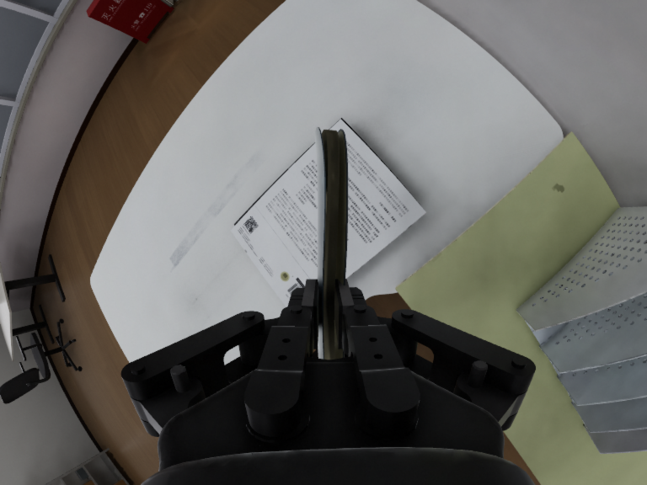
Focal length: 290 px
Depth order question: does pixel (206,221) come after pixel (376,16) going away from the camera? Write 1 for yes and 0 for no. 1
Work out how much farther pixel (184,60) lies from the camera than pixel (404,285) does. 1022 mm.
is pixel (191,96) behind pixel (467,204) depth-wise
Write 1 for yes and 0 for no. 1
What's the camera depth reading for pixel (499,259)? 378 mm.
